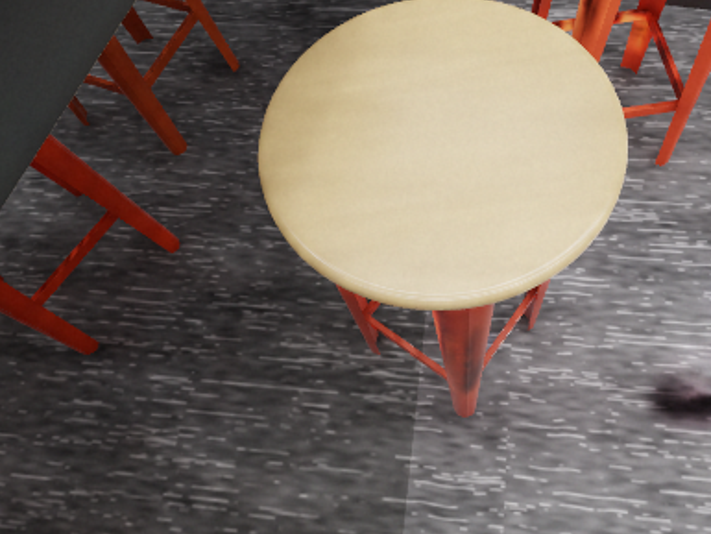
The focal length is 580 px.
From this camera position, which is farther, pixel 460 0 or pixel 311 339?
pixel 311 339

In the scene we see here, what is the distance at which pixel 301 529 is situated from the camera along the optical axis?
3.348 ft

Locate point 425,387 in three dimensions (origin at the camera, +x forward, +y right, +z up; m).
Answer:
(1.075, 0.137, -0.225)

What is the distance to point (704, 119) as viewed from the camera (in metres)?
1.188

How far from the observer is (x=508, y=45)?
541 mm

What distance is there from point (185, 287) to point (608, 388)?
2.831 feet

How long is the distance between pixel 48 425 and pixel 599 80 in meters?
1.147

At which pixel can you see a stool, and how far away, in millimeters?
(475, 185), 488 millimeters

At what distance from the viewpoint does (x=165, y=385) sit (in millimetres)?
1170

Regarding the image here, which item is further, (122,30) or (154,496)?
(122,30)

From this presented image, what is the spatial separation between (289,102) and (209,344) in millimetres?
736

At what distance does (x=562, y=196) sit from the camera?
1.540 ft

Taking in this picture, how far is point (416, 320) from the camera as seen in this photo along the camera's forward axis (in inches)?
44.45

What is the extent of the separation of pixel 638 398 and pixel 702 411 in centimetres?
11.3

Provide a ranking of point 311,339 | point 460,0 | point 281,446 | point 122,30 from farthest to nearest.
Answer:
point 122,30
point 311,339
point 281,446
point 460,0

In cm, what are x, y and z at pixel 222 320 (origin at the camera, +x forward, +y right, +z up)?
(120.3, -25.8, -10.7)

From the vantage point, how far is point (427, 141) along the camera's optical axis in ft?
1.685

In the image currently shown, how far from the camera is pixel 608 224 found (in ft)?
3.721
